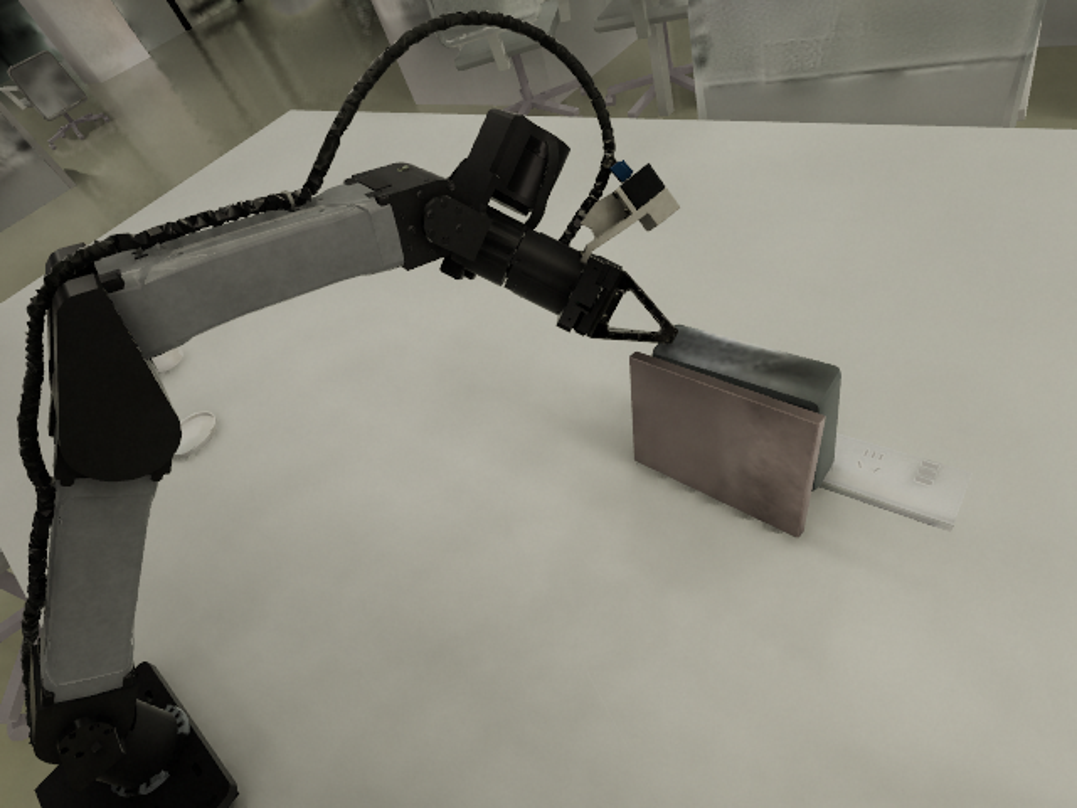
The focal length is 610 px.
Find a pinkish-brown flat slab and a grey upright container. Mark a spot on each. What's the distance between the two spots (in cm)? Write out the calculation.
Pinkish-brown flat slab: pixel (764, 446), depth: about 50.5 cm
Grey upright container: pixel (795, 371), depth: about 49.3 cm
Offset in the image plane: about 6.5 cm
Depth offset = 50.5 - 49.3 = 1.2 cm
Distance = sqrt(offset in the image plane^2 + depth offset^2) = sqrt(6.5^2 + 1.2^2) = 6.6 cm
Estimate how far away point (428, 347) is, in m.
0.880
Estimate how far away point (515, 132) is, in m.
0.473
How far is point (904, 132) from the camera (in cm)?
88.5
